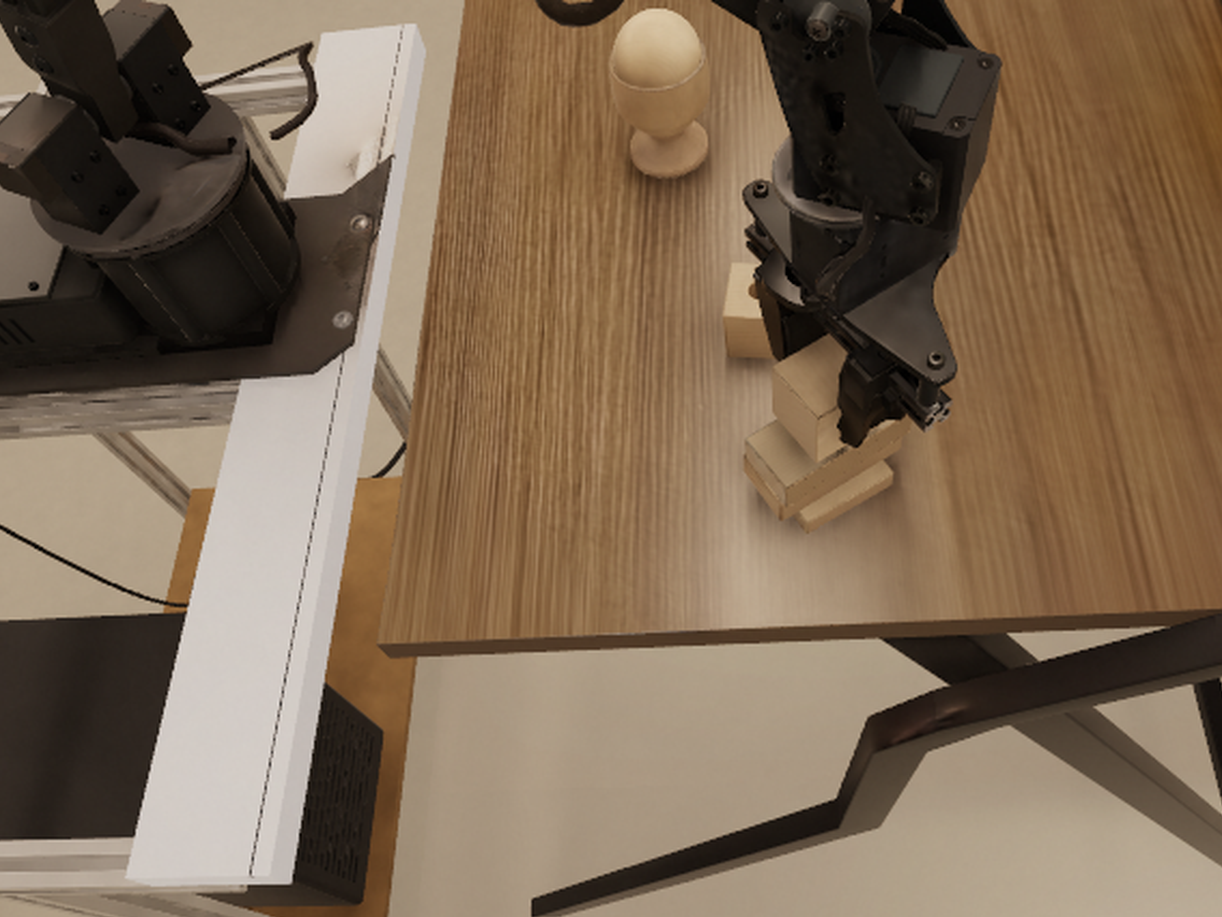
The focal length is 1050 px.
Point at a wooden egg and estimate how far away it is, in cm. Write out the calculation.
Position in the image: (655, 63)
Edges: (613, 48), (701, 48)
Size in pixels = 701 - 613 = 88 px
True size ≈ 4.1 cm
Distance = focal length · true size / size in pixels = 1050 · 4.1 / 88 = 48.9 cm
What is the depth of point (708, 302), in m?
0.497
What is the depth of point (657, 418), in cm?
47.0
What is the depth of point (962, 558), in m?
0.421
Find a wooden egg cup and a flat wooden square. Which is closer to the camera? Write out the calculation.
Wooden egg cup: at (655, 151), depth ≈ 53.5 cm
Flat wooden square: at (812, 515), depth ≈ 42.8 cm
Depths: 42.8 < 53.5
Answer: flat wooden square
